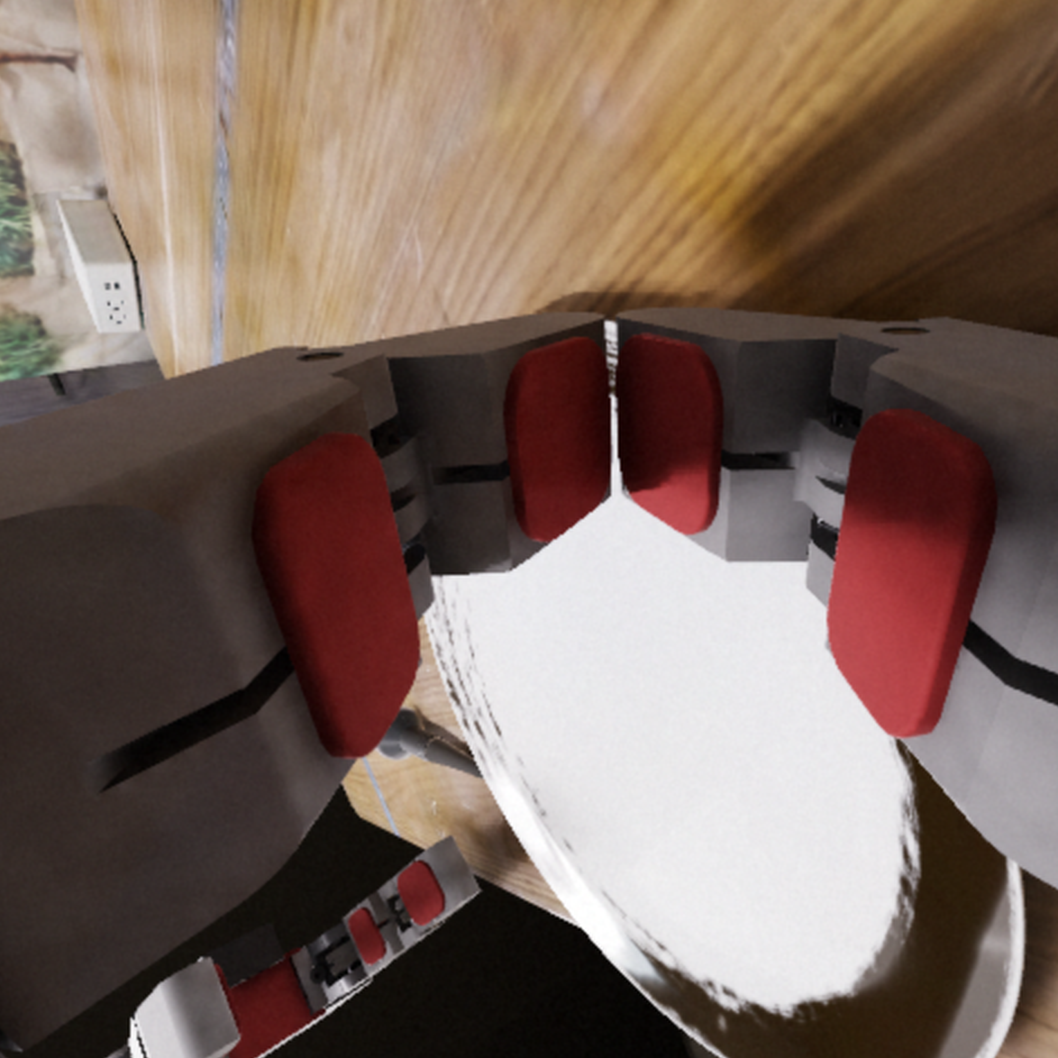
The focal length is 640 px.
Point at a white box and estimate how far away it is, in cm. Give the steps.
Position in the image: (113, 266)
Opposite edges: (88, 200), (123, 332)
Size in pixels = sqrt((123 - 88)^2 + (332 - 200)^2) = 137 px
Physical size ≈ 14.7 cm
Depth = focal length * physical size / size in pixels = 640 * 14.7 / 137 = 68.7 cm
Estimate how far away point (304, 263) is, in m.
0.32
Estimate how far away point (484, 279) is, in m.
0.21
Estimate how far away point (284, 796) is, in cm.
5.6
